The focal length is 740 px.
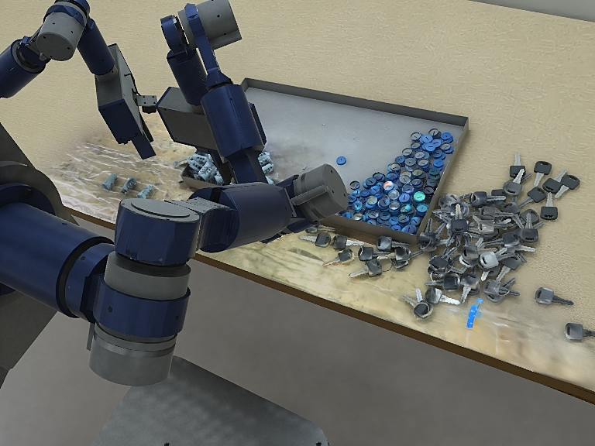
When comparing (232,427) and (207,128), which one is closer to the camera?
(207,128)

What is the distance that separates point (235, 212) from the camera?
733 mm

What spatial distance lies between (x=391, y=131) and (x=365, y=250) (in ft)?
0.851

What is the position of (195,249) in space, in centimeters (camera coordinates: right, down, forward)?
(-9.1, 2.4, 66.4)

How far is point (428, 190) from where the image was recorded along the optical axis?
122.8 centimetres

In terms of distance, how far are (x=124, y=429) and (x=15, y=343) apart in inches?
36.27

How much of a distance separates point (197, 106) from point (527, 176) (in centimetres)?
54.5

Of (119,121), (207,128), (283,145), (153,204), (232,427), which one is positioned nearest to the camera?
(153,204)

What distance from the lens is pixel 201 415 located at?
1700 mm

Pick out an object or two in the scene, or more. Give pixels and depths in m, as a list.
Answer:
- key [489,258]: 1.118 m

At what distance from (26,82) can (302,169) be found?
1.576ft

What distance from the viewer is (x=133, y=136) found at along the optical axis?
122.7 centimetres

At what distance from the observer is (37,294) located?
689mm

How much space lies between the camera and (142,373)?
65.2 centimetres

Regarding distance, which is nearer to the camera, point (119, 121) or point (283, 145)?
point (119, 121)

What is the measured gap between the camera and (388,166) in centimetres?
127.6

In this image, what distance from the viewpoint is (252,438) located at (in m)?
1.640

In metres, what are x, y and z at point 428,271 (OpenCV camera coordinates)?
(0.200, 0.074, 1.135)
